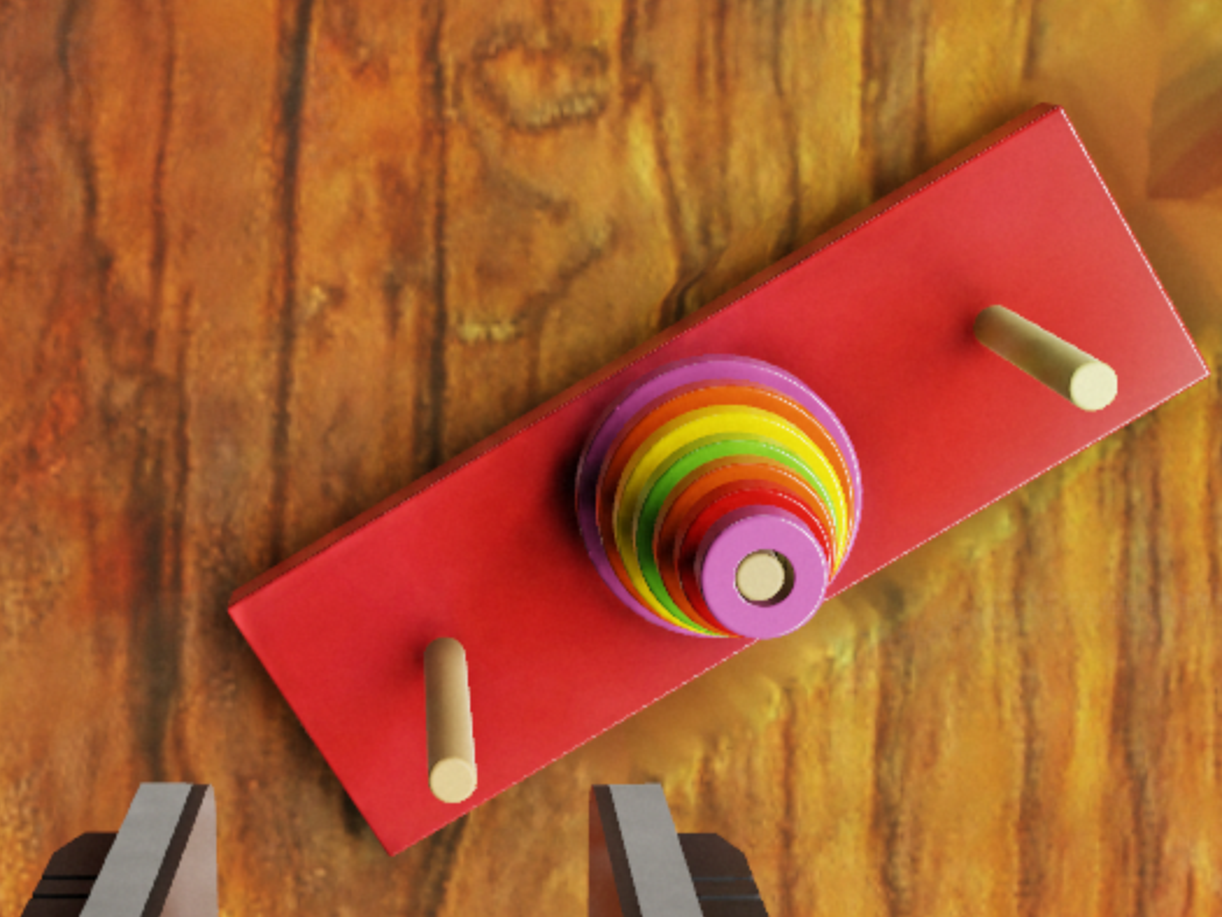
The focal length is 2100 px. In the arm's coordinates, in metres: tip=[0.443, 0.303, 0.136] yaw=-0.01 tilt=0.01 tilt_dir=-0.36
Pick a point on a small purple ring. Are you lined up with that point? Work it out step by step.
Small purple ring: pixel (792, 596)
Where the gripper would land: (419, 454)
Offset right in the picture ≈ 0.060 m
Offset up in the picture ≈ -0.007 m
Picture right, in the arm's axes = (cos(yaw), sin(yaw)) = (cos(-0.01), sin(-0.01)) = (1.000, -0.010)
Picture up, in the arm's axes = (-sin(yaw), cos(yaw)) = (0.010, 1.000)
Move = offset right × picture right + offset up × picture up = 0.060 × (1.000, -0.010) + (-0.007) × (0.010, 1.000) = (0.060, -0.008) m
Target = tip + move = (0.443, 0.303) + (0.060, -0.008) = (0.503, 0.295) m
Length of the move = √(0.060² + (-0.008)²) = 0.061 m
Lined up (within 0.02 m)? 0.061 ≥ 0.02, so no
